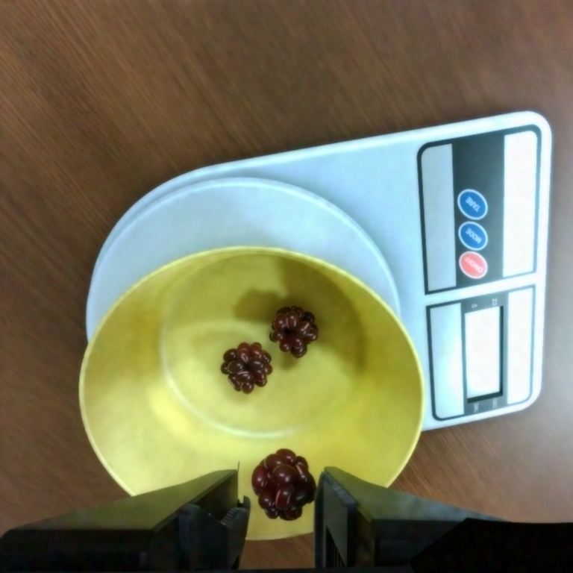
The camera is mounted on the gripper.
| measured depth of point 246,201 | 17.0 centimeters |
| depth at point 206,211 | 17.1 centimeters |
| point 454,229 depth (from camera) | 19.1 centimeters |
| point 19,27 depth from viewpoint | 18.2 centimeters |
